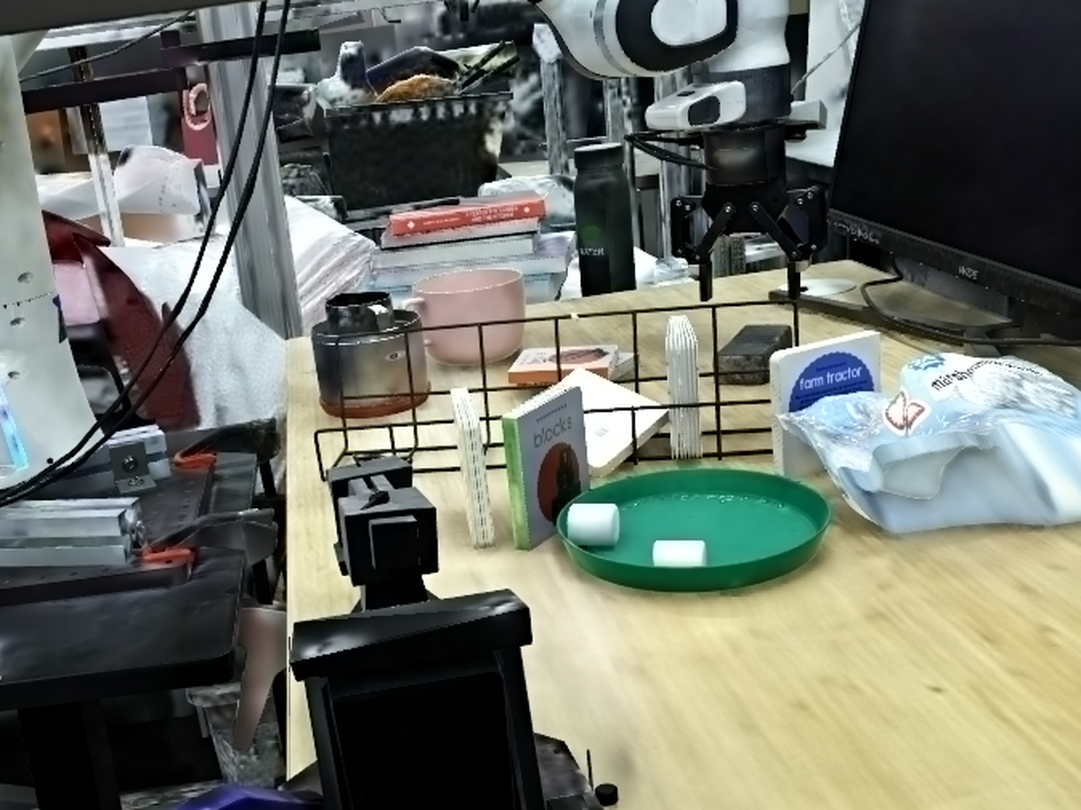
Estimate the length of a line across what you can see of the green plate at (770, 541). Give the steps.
Actual size ≈ 18.2 cm
Edge pixels: (558, 530), (827, 530)
Apparent size = 827 − 558 = 269 px
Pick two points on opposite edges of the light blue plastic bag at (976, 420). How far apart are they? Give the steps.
Actual size ≈ 11.7 cm
Edge pixels: (973, 357), (982, 524)
Apparent size = √((982 − 973)² + (524 − 357)²) = 167 px
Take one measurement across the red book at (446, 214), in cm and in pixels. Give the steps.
Actual size ≈ 22.4 cm
Edge pixels: (389, 222), (543, 202)
Apparent size = √((543 − 389)² + (222 − 202)²) = 155 px
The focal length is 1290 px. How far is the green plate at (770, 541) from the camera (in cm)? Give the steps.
Distance from the camera = focal length × actual size / apparent size = 1290 × 18.2 / 269 = 87.3 cm
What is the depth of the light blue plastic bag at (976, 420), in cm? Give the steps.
Distance from the camera = focal length × actual size / apparent size = 1290 × 11.7 / 167 = 90.4 cm
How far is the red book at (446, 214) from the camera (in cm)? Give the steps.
Distance from the camera = focal length × actual size / apparent size = 1290 × 22.4 / 155 = 186.4 cm
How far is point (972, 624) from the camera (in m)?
0.743
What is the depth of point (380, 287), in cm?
186.1
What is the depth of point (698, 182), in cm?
282.7
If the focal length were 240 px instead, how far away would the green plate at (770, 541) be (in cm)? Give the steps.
Distance from the camera = focal length × actual size / apparent size = 240 × 18.2 / 269 = 16.2 cm
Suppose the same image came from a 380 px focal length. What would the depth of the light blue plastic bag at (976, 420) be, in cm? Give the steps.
Distance from the camera = focal length × actual size / apparent size = 380 × 11.7 / 167 = 26.6 cm
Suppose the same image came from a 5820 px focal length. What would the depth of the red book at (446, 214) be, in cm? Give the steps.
Distance from the camera = focal length × actual size / apparent size = 5820 × 22.4 / 155 = 841.1 cm
